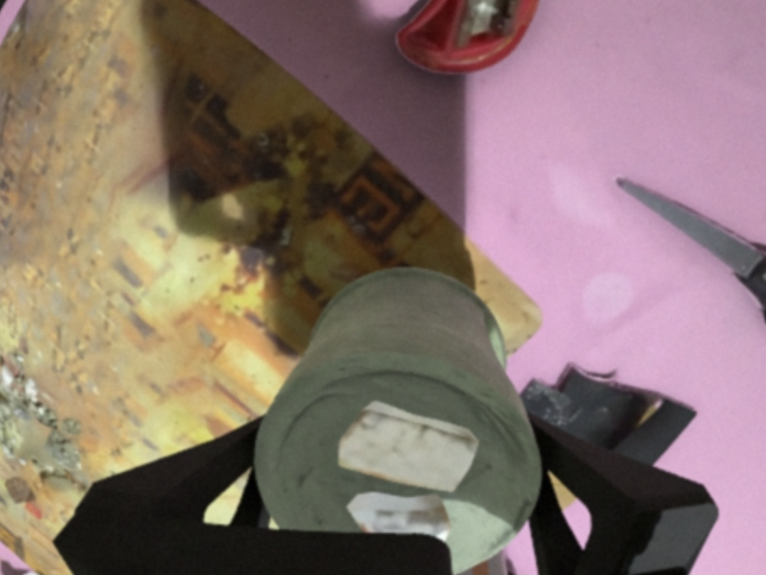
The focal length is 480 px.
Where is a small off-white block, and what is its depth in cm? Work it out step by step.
Pixel: (391, 449)
Edge pixels: (348, 430), (469, 467)
Size in the image = sqrt((469 - 348)^2 + (467 - 430)^2) = 127 px
True size: about 3.2 cm
Distance from the camera = focal length * true size / size in the image = 480 * 3.2 / 127 = 12.1 cm
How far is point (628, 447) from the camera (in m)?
0.25
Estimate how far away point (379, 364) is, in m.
0.11
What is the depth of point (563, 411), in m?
0.24
